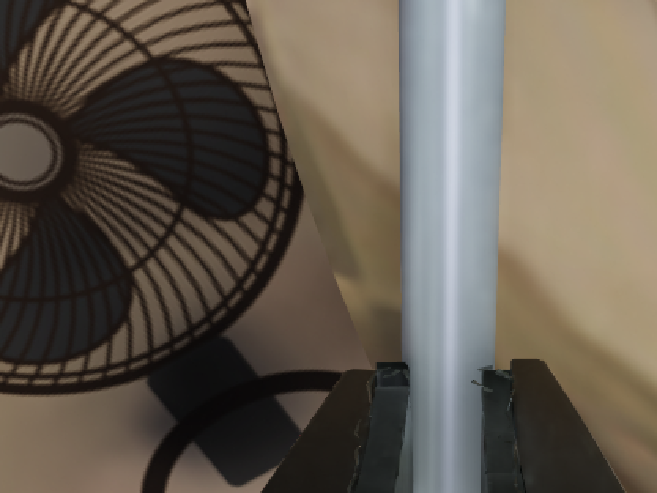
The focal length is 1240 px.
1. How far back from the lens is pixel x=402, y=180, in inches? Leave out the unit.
3.5
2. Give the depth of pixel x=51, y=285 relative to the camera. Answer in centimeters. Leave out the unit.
30.7
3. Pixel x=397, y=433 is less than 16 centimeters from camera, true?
yes
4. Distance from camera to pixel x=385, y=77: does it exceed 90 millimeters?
yes
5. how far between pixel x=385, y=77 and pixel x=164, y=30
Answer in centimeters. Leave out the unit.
10.2
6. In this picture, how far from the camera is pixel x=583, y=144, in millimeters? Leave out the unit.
158
